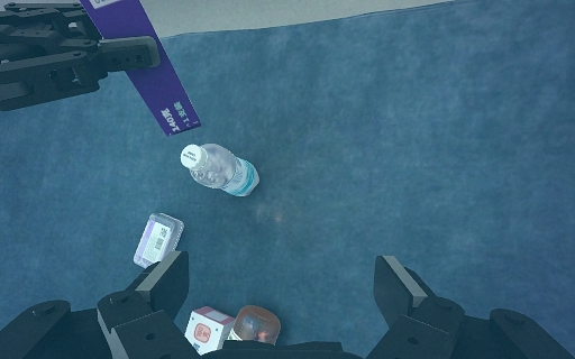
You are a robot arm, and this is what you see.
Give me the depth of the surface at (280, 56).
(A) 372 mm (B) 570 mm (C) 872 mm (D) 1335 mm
B
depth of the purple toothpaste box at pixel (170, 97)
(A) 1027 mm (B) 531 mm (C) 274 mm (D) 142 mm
C
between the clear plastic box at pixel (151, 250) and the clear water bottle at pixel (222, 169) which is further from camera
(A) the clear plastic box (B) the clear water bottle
A
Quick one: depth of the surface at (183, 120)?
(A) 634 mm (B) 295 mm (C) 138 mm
B
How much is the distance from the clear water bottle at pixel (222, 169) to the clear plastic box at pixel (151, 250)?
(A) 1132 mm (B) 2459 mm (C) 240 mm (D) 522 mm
C
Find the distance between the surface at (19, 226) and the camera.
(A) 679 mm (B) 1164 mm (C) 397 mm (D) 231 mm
A
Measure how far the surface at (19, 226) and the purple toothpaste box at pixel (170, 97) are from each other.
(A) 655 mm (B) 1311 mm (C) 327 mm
A
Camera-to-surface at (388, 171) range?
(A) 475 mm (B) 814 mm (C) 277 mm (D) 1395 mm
A
